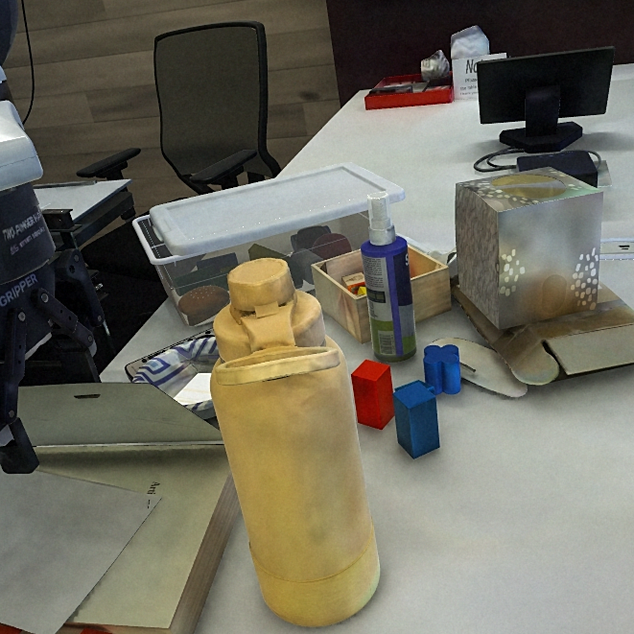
**is the white bin lid located at (251,209) more distant from the lens than the spot at pixel (436,9)
A) Yes
B) No**
B)

**Is it the case that the spot at pixel (239,600) lies farther from the camera than the red block located at (375,414)?
A) Yes
B) No**
B)

**Which is the more faraway one, the tissue box located at (504,226) or the chair located at (215,111)?
A) the tissue box
B) the chair**
B)

